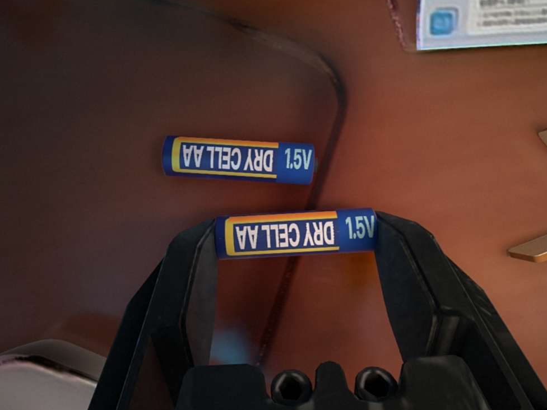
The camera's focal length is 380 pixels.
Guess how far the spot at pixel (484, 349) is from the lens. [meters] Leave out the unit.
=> 0.067
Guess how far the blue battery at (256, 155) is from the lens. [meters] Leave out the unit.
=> 0.120
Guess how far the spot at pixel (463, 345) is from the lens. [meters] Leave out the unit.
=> 0.075
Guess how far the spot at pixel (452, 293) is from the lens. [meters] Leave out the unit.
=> 0.077
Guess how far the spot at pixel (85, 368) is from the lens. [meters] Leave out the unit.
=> 0.115
